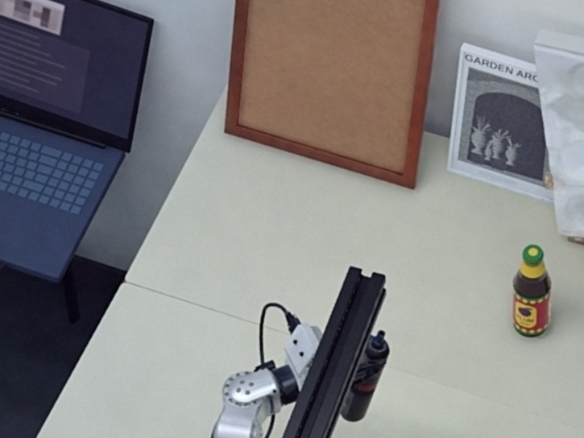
Is the brown framed cork board at x=296, y=43 at less than 200 cm from the camera?
no
Need depth of point x=461, y=51 from the camera.
490 cm
The plum tea bottle at x=536, y=290 — depth?
480 cm
how far is the plum tea bottle at x=536, y=290 from the laptop at x=2, y=55 in real life
98 cm
What's the range from the camera to the laptop at x=2, y=55?
531 cm
depth of point x=387, y=229
501 cm
